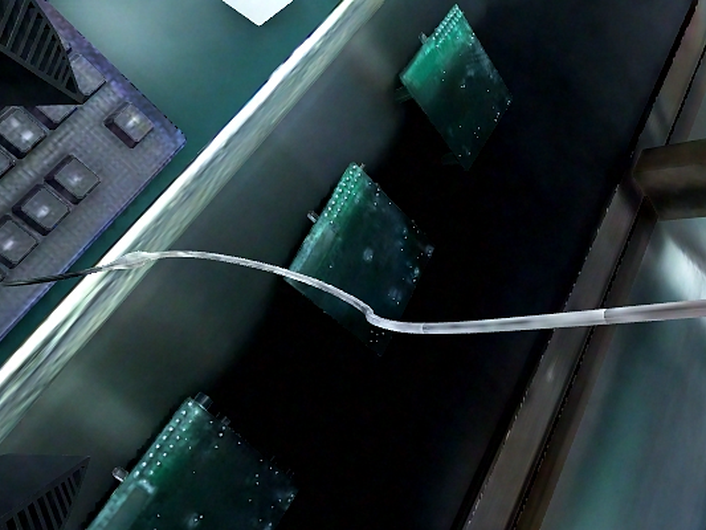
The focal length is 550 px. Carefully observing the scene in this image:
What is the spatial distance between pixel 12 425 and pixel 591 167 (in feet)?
1.790

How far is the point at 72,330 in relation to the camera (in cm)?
26.3

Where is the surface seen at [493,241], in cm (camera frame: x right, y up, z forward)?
(12.0, 2.0, 47.4)

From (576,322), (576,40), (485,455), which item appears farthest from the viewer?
(576,40)

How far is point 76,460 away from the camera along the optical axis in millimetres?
144

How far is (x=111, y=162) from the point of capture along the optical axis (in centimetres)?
25.9

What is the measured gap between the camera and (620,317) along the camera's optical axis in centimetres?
7.0

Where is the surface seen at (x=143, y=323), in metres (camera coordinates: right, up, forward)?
(-0.111, -0.031, 0.293)

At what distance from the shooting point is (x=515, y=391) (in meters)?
0.485

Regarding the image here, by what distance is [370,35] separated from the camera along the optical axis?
39.8cm

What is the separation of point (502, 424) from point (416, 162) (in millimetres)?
233

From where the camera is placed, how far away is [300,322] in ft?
1.156

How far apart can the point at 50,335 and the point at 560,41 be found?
52.0 centimetres

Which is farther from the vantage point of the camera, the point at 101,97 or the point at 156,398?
the point at 156,398

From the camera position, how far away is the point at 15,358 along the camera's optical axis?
24.9 centimetres

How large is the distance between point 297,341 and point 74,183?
0.162 metres

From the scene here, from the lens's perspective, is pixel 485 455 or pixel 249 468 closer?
pixel 249 468
